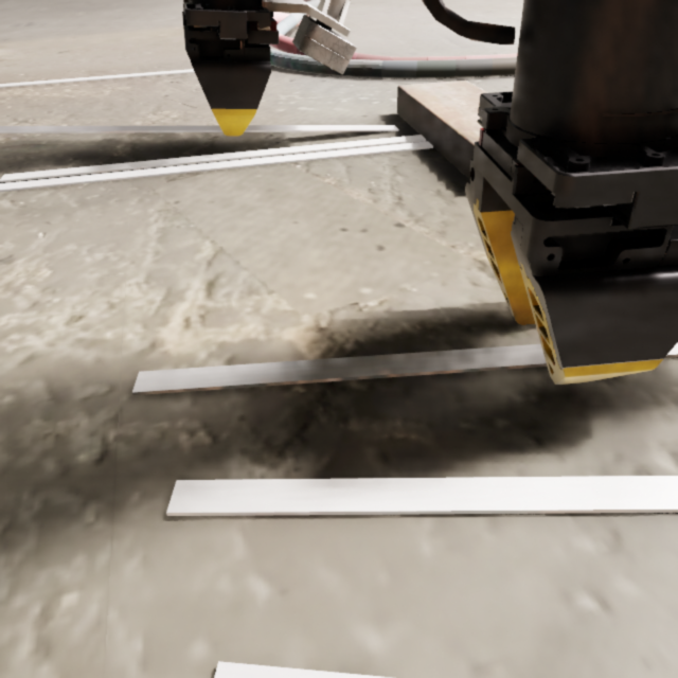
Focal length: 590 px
Euclidean distance the straight strip at (18,128) to the spot at pixel (670,254) ... 47.9 cm
depth separation the flat strip at (510,355) to the spot at pixel (163,165) ... 21.9 cm
the spot at pixel (466,366) ↔ the flat strip at (510,355) distance ... 2.1 cm
Euclidean the spot at pixel (163,165)–the spot at pixel (286,364) ... 29.1 cm
camera-to-spot at pixel (356,154) distance ... 48.3 cm
the spot at pixel (670,254) z distance from camera ... 18.7 cm
the straight strip at (18,128) distance from viewpoint ... 47.0 cm
the spot at pixel (286,364) camera range ... 25.7 cm
